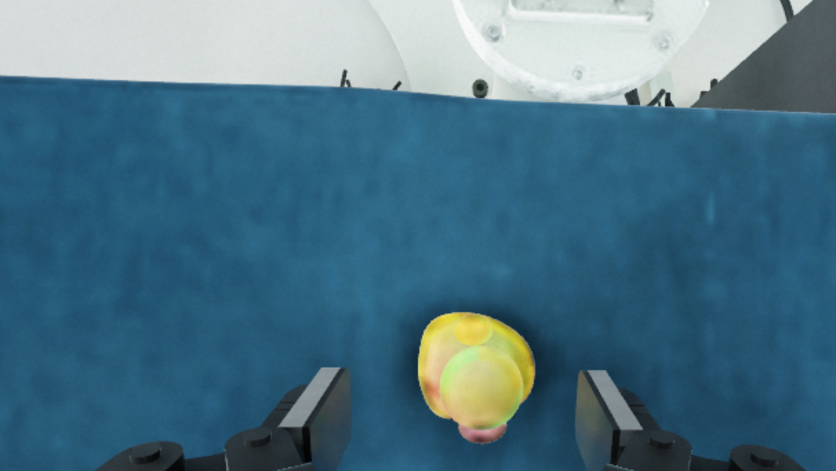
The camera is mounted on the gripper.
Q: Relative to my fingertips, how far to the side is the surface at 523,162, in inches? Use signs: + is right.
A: 0.8
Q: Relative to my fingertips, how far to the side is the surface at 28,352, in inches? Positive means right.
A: -5.7
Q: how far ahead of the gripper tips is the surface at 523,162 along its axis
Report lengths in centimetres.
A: 4.9
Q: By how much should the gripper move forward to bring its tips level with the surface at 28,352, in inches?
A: 1.3
